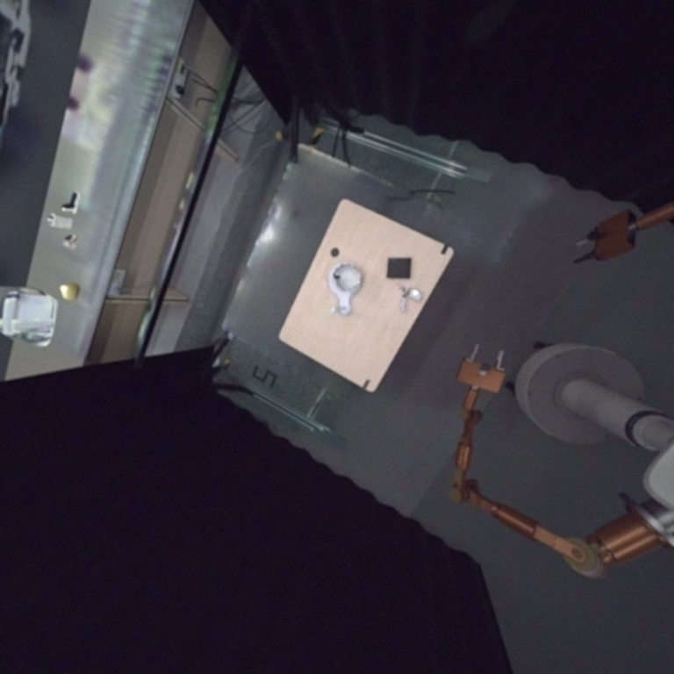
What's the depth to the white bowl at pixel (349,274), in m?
1.34
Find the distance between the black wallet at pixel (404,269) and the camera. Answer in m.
1.28
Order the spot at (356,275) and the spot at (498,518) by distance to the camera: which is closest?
spot at (498,518)
